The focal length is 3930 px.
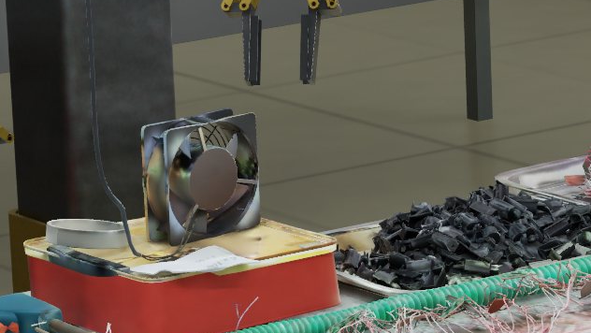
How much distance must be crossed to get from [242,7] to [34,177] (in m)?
0.517

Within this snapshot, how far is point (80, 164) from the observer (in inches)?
169.83

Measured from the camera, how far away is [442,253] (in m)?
3.976

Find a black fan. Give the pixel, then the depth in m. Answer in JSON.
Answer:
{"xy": [237, 180], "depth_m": 3.968}

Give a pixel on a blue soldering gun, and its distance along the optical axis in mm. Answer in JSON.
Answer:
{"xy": [9, 311], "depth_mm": 3828}

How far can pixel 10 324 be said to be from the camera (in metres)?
3.824

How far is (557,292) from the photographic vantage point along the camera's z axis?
3.834 meters

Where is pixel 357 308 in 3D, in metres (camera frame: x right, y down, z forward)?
(0.060, 0.137, 3.807)

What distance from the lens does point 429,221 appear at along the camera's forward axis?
404.2 centimetres

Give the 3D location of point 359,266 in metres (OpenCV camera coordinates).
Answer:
(0.065, 0.101, 3.987)

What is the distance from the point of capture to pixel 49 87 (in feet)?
14.190

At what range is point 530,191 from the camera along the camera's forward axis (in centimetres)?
425.2

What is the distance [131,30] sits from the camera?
14.178ft
